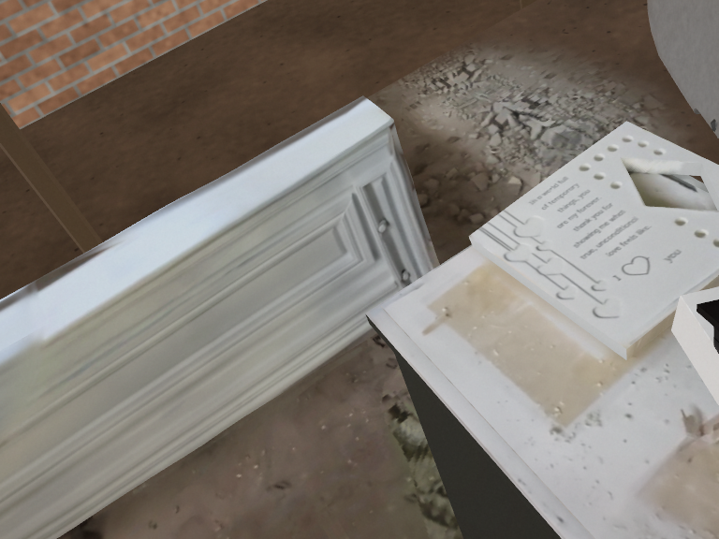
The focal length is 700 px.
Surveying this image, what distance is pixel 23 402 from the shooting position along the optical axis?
57.39 inches

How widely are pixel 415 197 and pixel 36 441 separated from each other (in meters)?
1.045

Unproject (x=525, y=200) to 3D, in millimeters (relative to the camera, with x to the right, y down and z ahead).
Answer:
(190, -79, 799)

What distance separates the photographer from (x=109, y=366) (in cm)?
154.1

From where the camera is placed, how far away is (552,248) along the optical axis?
741 mm

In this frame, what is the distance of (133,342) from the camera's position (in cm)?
153.5

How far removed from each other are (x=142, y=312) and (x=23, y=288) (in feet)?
0.821

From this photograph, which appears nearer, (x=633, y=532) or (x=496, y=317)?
(x=633, y=532)

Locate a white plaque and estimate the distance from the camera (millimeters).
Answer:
(618, 244), 722 millimeters

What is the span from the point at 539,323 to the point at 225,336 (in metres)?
1.111

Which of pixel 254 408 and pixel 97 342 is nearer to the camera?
pixel 97 342

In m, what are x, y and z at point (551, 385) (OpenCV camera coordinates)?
(0.180, 0.108, 0.654)

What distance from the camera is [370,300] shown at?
1829 mm

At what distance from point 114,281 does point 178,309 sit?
185 mm

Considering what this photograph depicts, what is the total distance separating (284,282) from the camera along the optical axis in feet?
5.546

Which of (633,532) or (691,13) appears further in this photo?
(633,532)

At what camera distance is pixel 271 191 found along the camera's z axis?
1.467m

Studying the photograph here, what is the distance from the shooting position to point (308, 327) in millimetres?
1786
